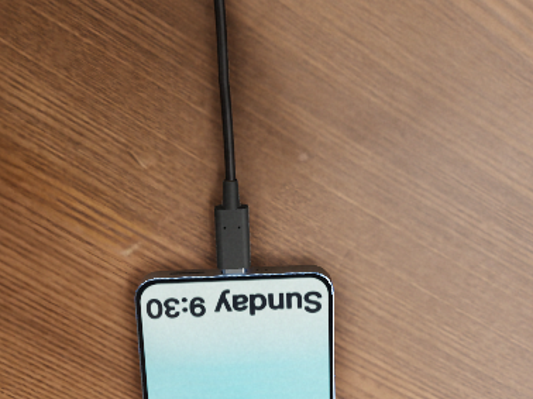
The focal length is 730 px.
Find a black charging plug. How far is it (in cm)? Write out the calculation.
Position in the image: (226, 240)
Edges: (230, 180), (233, 273)
Apparent size = √((233 - 230)² + (273 - 180)²) = 93 px
Real size ≈ 3.4 cm
Distance = focal length · real size / apparent size = 730 · 3.4 / 93 = 26.7 cm
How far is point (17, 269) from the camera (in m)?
0.260
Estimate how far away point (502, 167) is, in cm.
26.1
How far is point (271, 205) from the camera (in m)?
0.260
